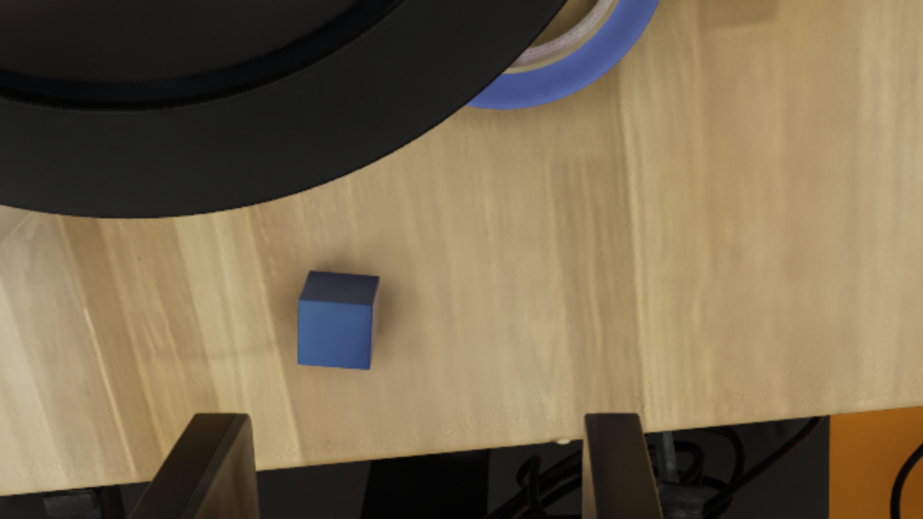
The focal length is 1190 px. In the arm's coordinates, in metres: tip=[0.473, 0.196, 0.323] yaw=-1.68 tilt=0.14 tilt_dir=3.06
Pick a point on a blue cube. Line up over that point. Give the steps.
Blue cube: pixel (325, 301)
Going straight down, the gripper lands at: (473, 30)
Offset right in the image ≈ -0.052 m
Offset up in the image ≈ -0.086 m
Image right, in the arm's axes = (cos(yaw), sin(yaw)) = (cos(-1.68), sin(-1.68)) = (-0.109, -0.994)
Image up, in the arm's axes = (-sin(yaw), cos(yaw)) = (0.994, -0.109)
Move = offset right × image right + offset up × image up = -0.052 × (-0.109, -0.994) + (-0.086) × (0.994, -0.109) = (-0.080, 0.061) m
New position = tip + move = (0.473, 0.196) + (-0.080, 0.061) = (0.393, 0.257) m
Length of the move = √((-0.080)² + 0.061²) = 0.101 m
Lined up before moving (within 0.02 m)? 0.101 ≥ 0.02, so no
